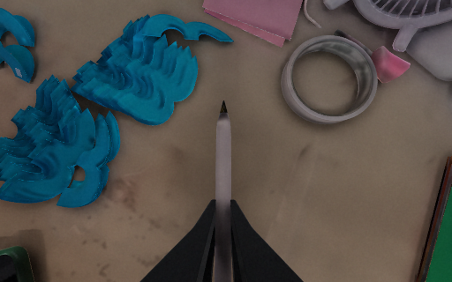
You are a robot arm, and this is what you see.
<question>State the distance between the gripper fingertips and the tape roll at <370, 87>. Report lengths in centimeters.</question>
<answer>18.6</answer>
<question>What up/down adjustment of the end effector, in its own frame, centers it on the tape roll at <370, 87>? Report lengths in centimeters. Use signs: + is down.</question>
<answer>-7.2</answer>
